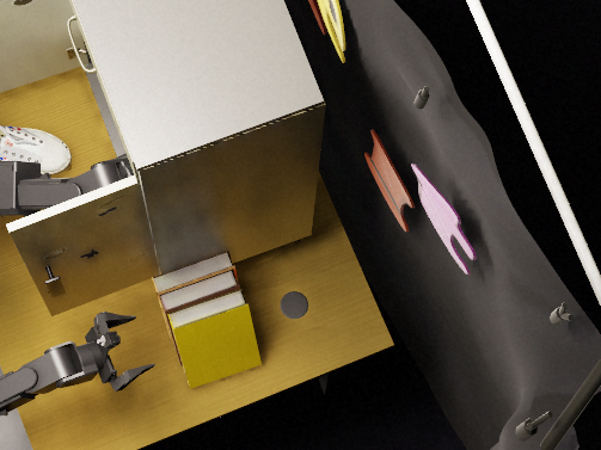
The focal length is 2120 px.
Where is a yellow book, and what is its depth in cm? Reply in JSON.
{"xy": [225, 343], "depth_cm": 429.6}
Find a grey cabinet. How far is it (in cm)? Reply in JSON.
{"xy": [214, 104], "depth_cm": 344.0}
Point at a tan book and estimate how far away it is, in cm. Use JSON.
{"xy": [194, 276], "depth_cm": 421.5}
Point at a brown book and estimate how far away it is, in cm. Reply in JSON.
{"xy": [226, 282], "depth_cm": 421.2}
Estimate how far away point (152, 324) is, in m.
4.455
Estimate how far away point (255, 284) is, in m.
4.469
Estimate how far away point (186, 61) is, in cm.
345.6
